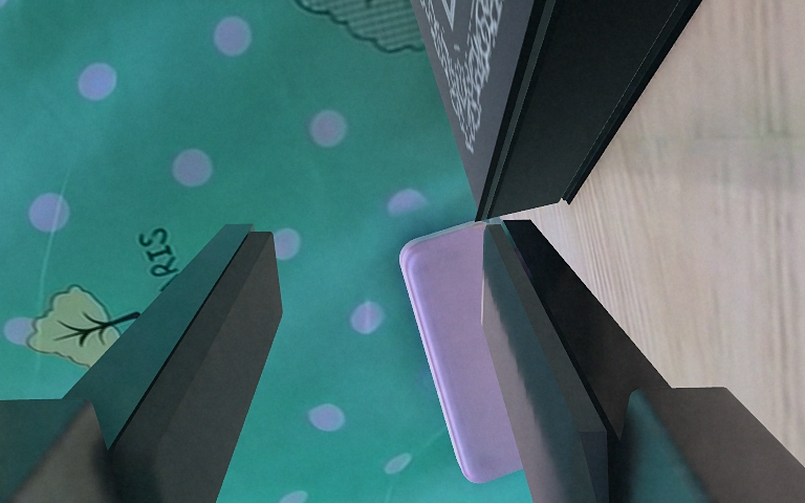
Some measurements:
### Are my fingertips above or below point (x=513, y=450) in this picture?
above

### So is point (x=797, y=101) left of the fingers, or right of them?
right

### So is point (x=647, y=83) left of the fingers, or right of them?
right

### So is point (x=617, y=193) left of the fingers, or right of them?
right

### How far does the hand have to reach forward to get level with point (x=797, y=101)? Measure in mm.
about 60 millimeters

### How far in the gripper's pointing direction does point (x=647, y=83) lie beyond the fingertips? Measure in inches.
about 4.5 inches

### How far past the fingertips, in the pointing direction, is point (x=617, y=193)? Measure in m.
about 0.141 meters

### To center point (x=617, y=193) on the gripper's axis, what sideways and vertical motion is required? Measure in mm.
right 98 millimeters / down 35 millimeters

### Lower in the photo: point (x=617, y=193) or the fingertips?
the fingertips

